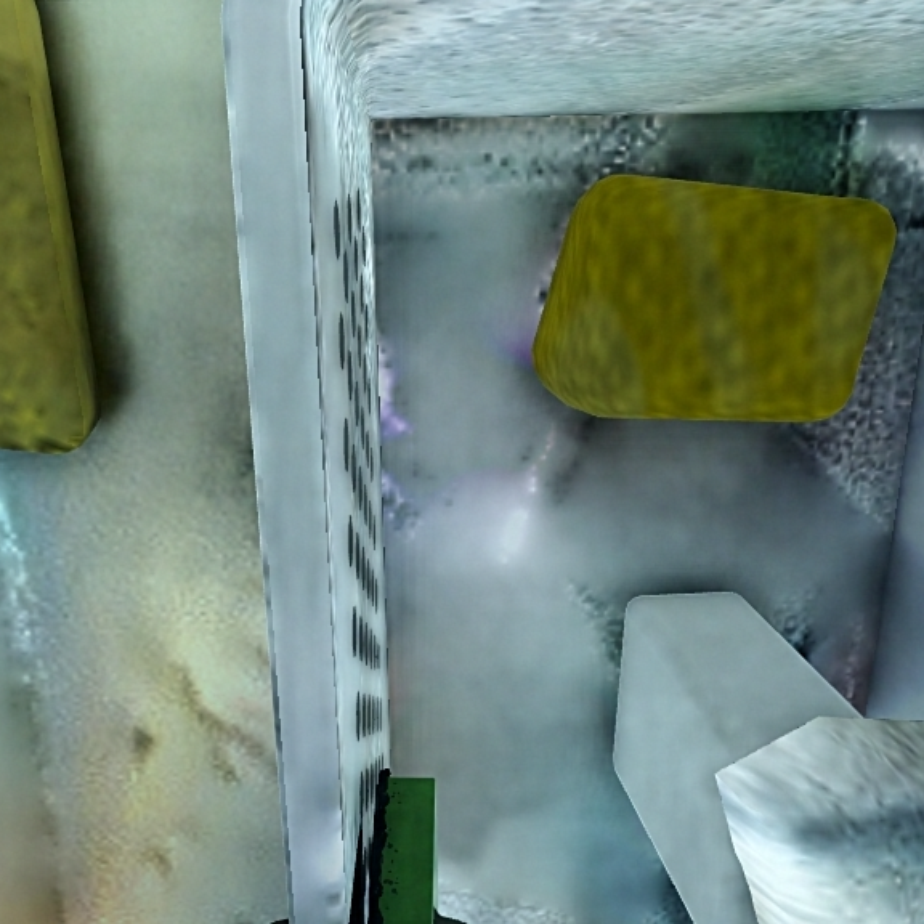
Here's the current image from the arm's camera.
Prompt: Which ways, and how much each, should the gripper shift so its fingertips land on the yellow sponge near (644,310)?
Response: Right 51mm, up 70mm, forward 61mm

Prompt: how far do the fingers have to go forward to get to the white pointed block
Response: 8mm

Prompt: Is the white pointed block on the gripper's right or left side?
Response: Right

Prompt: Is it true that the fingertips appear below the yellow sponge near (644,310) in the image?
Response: Yes

